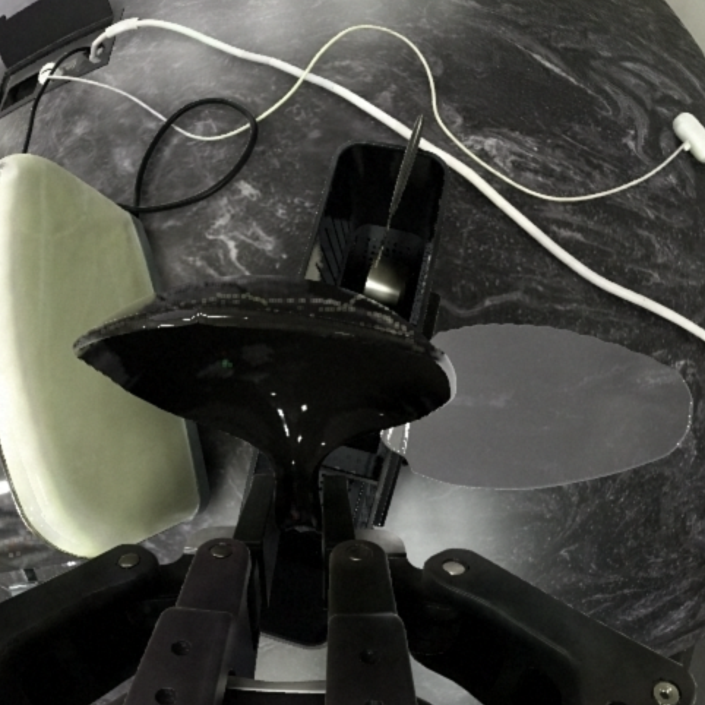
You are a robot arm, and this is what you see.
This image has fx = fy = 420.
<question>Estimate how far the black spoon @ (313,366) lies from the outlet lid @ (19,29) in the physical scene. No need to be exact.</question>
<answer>70 cm</answer>
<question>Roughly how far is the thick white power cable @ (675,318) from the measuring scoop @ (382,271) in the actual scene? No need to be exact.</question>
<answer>26 cm</answer>
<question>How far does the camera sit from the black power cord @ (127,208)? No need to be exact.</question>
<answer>30 cm</answer>
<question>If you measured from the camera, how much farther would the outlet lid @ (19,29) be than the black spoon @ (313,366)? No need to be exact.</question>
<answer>24 cm</answer>
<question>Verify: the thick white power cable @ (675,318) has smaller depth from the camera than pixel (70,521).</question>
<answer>nope</answer>
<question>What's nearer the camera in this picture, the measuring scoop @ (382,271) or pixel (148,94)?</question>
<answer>the measuring scoop @ (382,271)</answer>
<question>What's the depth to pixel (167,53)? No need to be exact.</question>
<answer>35 cm</answer>
